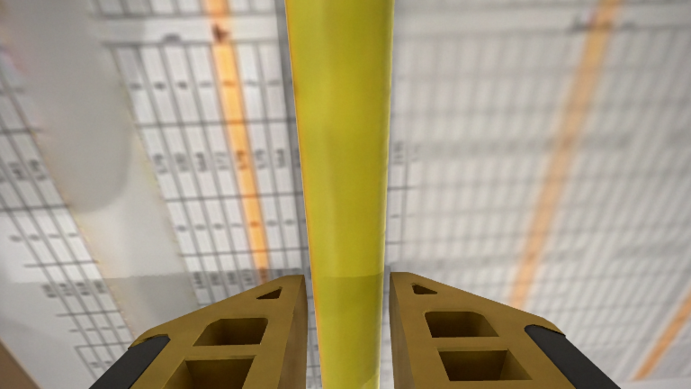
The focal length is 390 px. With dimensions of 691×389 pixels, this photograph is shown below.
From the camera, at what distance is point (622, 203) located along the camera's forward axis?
0.090 metres

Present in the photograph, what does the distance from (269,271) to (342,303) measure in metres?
0.019

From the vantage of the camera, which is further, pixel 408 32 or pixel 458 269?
pixel 458 269

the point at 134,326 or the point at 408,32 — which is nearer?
the point at 408,32

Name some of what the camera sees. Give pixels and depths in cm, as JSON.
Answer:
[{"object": "yellow tube", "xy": [350, 50], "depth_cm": 6.1}]

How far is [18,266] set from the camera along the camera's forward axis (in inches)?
3.43

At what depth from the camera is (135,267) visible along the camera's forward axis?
0.090 m

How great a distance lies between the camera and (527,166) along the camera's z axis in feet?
0.270

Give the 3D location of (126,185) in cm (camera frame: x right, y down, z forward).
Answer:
(-4.3, -0.2, 7.8)

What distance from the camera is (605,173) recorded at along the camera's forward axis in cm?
8.5

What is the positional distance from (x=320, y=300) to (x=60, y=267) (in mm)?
59

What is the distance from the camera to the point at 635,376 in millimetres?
131

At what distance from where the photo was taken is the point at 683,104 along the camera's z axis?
3.04 inches

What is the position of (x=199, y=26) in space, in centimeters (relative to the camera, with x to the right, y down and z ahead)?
(-2.3, -2.7, 6.3)

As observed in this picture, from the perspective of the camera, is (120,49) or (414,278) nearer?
(120,49)

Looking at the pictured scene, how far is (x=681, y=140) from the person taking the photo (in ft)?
0.268

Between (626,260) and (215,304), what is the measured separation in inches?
3.93

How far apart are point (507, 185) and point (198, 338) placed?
0.067 m
